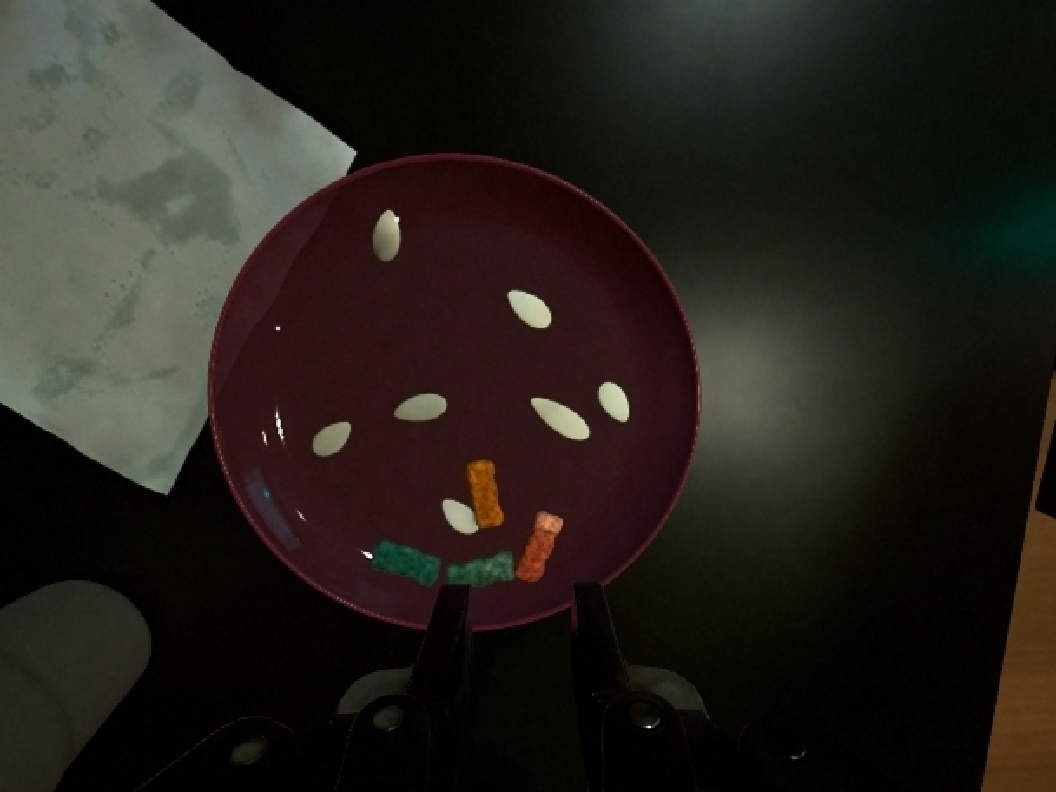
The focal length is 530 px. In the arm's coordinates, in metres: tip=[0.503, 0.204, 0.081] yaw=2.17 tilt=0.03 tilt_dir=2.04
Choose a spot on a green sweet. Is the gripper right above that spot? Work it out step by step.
Green sweet: pixel (502, 567)
Going straight down, the gripper lands at: (515, 471)
Error right in the image ≈ -0.006 m
Error up in the image ≈ -0.039 m
Image right, in the arm's axes = (cos(yaw), sin(yaw)) = (cos(2.17), sin(2.17)) = (-0.564, 0.826)
Image up, in the arm's axes = (-sin(yaw), cos(yaw)) = (-0.826, -0.564)
Move = error right · image right + error up · image up = -0.006 · (-0.564, 0.826) + (-0.039) · (-0.826, -0.564) = (0.036, 0.017) m
New position = tip + move = (0.503, 0.204) + (0.036, 0.017) = (0.539, 0.221) m
Distance to move = √(0.036² + 0.017²) = 0.040 m
Lined up (within 0.02 m)? 0.040 ≥ 0.02, so no
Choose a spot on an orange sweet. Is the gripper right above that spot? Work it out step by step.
Orange sweet: pixel (480, 488)
Going straight down, the gripper lands at: (515, 471)
Error right in the image ≈ -0.016 m
Error up in the image ≈ -0.005 m
Image right, in the arm's axes = (cos(yaw), sin(yaw)) = (cos(2.17), sin(2.17)) = (-0.564, 0.826)
Image up, in the arm's axes = (-sin(yaw), cos(yaw)) = (-0.826, -0.564)
Move = error right · image right + error up · image up = -0.016 · (-0.564, 0.826) + (-0.005) · (-0.826, -0.564) = (0.013, -0.010) m
New position = tip + move = (0.503, 0.204) + (0.013, -0.010) = (0.516, 0.194) m
Distance to move = √(0.013² + (-0.010)²) = 0.016 m
Lined up (within 0.02 m)? 0.016 < 0.02, so yes
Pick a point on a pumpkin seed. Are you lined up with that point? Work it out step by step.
Pumpkin seed: pixel (422, 405)
Going straight down, the gripper lands at: (515, 471)
Error right in the image ≈ -0.039 m
Error up in the image ≈ 0.030 m
Image right, in the arm's axes = (cos(yaw), sin(yaw)) = (cos(2.17), sin(2.17)) = (-0.564, 0.826)
Image up, in the arm's axes = (-sin(yaw), cos(yaw)) = (-0.826, -0.564)
Move = error right · image right + error up · image up = -0.039 · (-0.564, 0.826) + 0.030 · (-0.826, -0.564) = (-0.003, -0.049) m
New position = tip + move = (0.503, 0.204) + (-0.003, -0.049) = (0.500, 0.155) m
Distance to move = √((-0.003)² + (-0.049)²) = 0.049 m
Lined up (within 0.02 m)? 0.049 ≥ 0.02, so no
